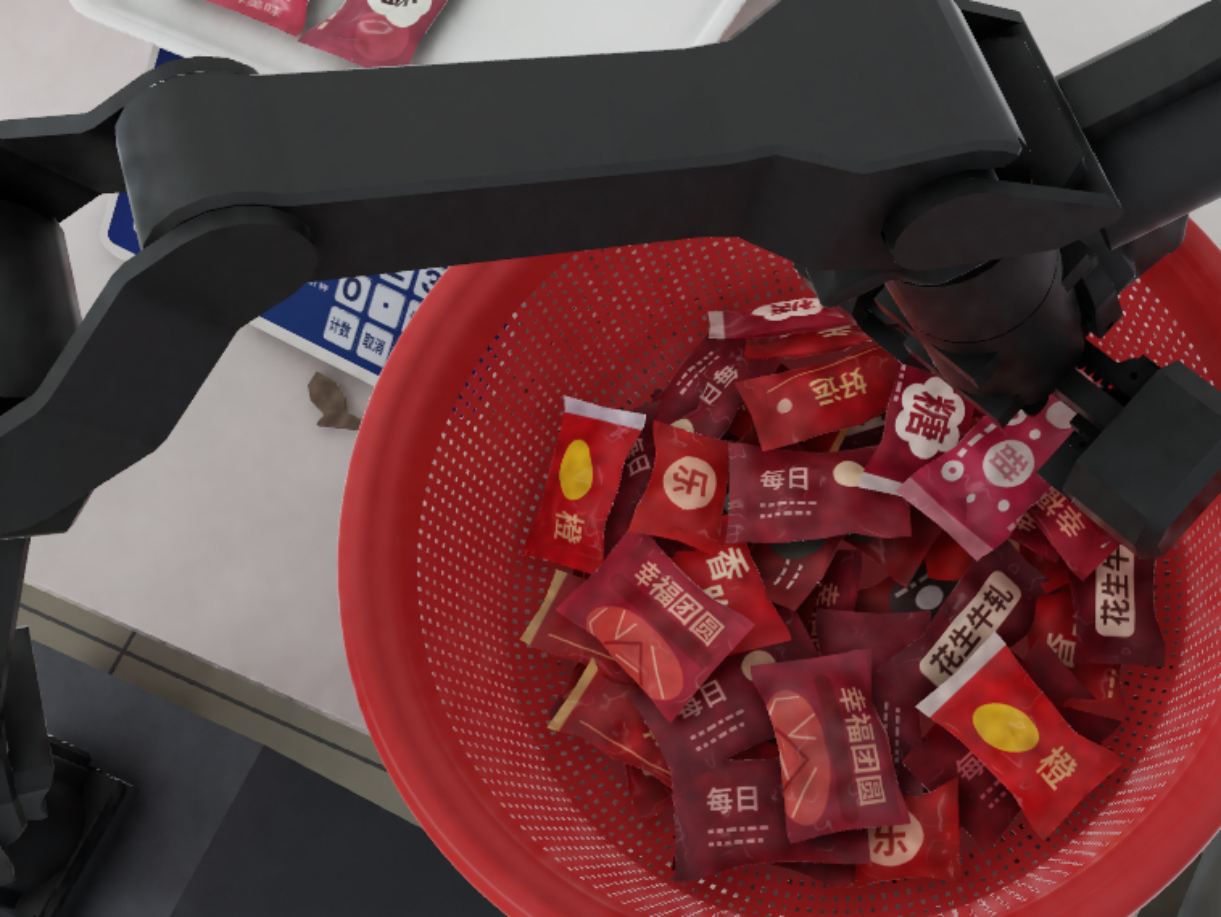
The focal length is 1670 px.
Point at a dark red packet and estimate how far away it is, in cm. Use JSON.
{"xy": [836, 724], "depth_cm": 65.9}
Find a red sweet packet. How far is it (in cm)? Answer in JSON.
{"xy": [579, 521], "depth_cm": 70.8}
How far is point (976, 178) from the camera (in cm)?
44.7
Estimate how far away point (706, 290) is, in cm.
75.4
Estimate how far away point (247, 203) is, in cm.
37.2
